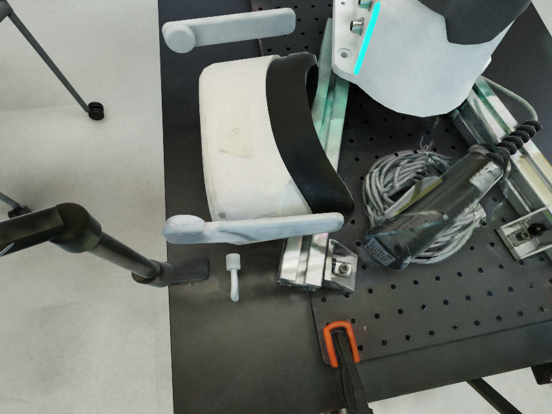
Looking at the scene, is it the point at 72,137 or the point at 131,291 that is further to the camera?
the point at 72,137

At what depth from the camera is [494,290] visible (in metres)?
0.356

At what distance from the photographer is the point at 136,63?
4.479ft

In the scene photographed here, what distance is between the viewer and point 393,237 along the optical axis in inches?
12.46

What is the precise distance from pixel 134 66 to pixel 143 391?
115.7 centimetres

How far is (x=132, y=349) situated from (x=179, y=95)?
82.4 cm

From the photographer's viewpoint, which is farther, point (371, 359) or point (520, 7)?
point (371, 359)

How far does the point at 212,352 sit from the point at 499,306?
29.8 centimetres

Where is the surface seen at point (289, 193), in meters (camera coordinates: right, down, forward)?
(0.010, -0.010, 0.252)

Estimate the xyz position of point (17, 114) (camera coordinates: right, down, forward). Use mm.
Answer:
(-921, -330, 1242)

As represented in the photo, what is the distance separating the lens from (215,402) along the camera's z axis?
1.028 ft

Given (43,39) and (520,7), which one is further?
(43,39)

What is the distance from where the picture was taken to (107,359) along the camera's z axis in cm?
96.6

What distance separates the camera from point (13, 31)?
1384 millimetres

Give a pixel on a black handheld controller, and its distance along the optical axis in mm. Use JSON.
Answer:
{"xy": [452, 209], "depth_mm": 331}

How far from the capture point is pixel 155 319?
1012mm

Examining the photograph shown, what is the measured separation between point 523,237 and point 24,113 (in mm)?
1512

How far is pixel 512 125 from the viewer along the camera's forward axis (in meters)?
0.387
